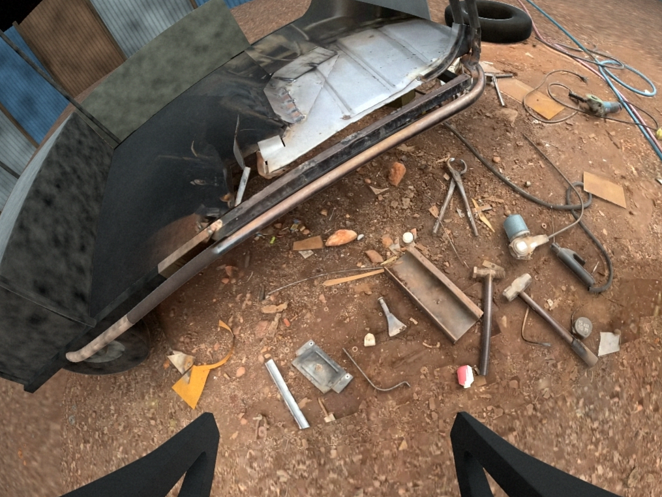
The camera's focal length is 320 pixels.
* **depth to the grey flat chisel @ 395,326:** 92.8 centimetres
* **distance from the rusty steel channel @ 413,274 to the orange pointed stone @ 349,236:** 25.9 centimetres
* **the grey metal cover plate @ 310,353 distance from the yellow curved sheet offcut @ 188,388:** 47.1 centimetres
